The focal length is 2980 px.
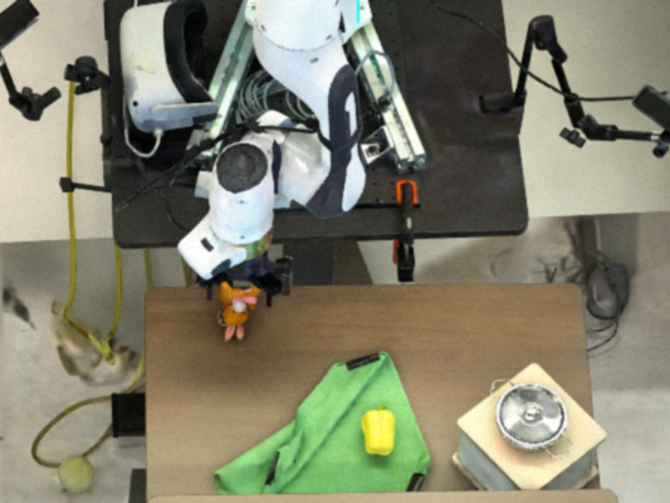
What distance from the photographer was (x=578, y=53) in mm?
5404

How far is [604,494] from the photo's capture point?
13.092ft

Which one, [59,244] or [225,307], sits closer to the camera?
[225,307]

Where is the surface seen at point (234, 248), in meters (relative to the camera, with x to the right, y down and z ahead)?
(-0.136, -0.004, 4.035)

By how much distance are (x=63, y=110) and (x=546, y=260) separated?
89.9 centimetres

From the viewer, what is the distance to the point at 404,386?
4.21m

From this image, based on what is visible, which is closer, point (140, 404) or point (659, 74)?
point (140, 404)

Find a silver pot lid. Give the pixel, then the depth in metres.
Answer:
[527, 424], 4.025 metres

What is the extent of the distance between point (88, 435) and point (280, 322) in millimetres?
800

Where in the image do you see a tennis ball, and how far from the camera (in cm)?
(81, 472), 485.4 cm

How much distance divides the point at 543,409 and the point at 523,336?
0.793ft

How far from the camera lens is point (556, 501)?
398.3 cm

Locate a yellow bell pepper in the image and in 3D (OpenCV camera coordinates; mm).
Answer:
[384,419], at (68, 233, 4129)

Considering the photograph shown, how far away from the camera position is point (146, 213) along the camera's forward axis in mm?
4299

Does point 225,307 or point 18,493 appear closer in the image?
point 225,307

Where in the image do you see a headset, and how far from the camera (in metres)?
(157, 73), 4.242 metres

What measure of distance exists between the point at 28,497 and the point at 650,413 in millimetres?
1051

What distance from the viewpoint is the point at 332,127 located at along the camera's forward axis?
3.90 meters

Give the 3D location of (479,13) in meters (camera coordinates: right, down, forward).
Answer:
(0.219, -0.361, 4.508)

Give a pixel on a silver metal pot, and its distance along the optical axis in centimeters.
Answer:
(536,452), 403.0 centimeters

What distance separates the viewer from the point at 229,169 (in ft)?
12.92

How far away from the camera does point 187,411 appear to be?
4.17m
